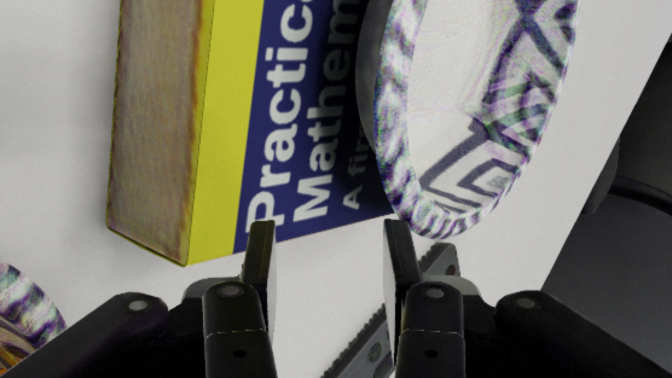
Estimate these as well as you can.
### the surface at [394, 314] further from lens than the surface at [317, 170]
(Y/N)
N.

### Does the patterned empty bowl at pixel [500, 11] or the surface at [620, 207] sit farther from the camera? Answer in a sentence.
Given the patterned empty bowl at pixel [500, 11] and the surface at [620, 207], the farther one from the lens is the surface at [620, 207].

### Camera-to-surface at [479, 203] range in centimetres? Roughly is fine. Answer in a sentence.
The range from the camera to the surface at [479, 203] is 35 cm.

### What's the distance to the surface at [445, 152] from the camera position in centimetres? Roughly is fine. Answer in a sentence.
The camera is separated from the surface at [445, 152] by 37 cm.

